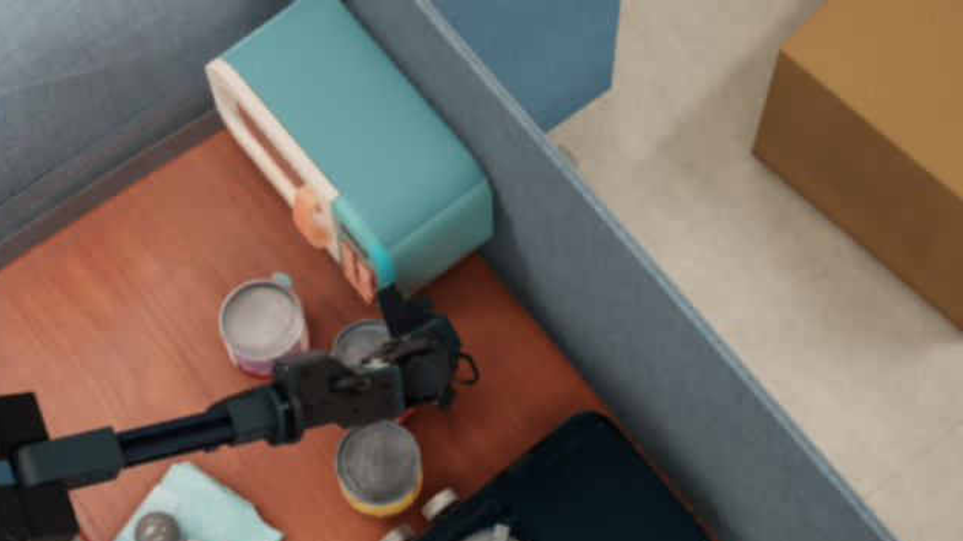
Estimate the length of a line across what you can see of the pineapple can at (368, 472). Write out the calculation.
True span ≈ 6.3 cm
Opposite edges: (338, 480), (419, 460)
Span in pixels = sqrt((419 - 338)^2 + (480 - 460)^2) = 83 px
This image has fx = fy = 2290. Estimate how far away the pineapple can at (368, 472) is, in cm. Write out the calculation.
Distance from the camera = focal length * true span / span in pixels = 2290 * 6.3 / 83 = 173.8 cm
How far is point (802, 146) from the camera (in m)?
2.430
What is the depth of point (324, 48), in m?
1.714
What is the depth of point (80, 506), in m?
1.772
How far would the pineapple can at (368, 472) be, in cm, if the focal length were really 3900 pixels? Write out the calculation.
Distance from the camera = focal length * true span / span in pixels = 3900 * 6.3 / 83 = 296.0 cm
